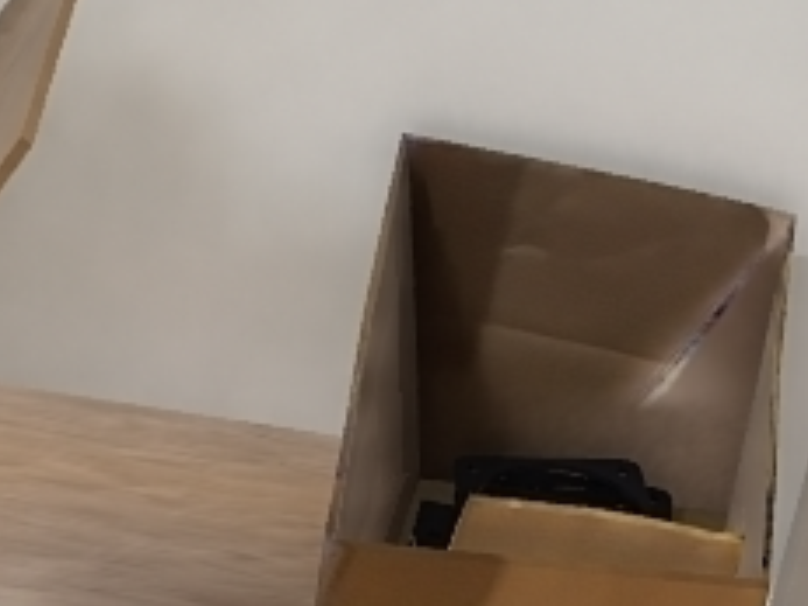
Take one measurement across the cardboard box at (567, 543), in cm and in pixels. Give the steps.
Physical size ≈ 9.5 cm
Edge pixels: (332, 502), (769, 578)
Size in pixels = √((769 − 332)² + (578 − 502)²) = 444 px
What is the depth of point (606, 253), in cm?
65.1
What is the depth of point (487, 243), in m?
0.651
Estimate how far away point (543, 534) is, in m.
0.521
